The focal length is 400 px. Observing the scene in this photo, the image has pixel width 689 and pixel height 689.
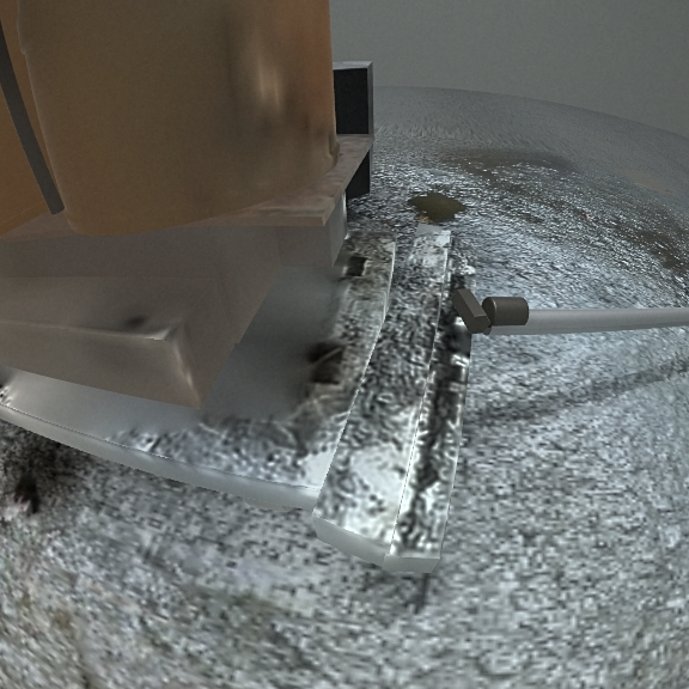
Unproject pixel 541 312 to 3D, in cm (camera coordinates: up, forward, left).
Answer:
(2.3, 26.5, -14.3)

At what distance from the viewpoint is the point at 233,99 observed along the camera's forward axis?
14.4 centimetres

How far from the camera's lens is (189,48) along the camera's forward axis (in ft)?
0.396

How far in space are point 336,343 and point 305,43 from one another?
0.189 metres

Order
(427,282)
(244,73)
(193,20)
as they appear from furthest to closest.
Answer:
(427,282) → (244,73) → (193,20)

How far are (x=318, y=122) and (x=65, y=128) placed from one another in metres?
0.129

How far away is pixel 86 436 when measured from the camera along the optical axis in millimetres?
221

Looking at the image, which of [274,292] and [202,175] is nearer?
[202,175]

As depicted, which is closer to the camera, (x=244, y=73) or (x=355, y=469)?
(x=244, y=73)

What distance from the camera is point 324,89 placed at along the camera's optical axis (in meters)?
0.182

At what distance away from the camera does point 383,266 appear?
0.349 meters

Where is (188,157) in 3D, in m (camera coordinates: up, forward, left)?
(0.081, 0.151, 0.068)

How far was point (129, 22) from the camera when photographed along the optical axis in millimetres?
104

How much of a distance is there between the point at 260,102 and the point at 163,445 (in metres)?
0.192

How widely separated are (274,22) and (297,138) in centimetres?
6.0

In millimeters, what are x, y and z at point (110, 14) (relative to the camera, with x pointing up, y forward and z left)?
(131, 100, 95)

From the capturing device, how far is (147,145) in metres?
0.142

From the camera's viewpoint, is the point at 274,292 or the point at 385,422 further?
the point at 274,292

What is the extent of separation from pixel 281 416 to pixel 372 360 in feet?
0.220

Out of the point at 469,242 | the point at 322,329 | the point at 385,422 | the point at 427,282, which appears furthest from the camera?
the point at 469,242

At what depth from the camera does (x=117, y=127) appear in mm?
134

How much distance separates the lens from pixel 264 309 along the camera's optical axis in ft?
1.015

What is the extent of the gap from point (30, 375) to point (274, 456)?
238 mm
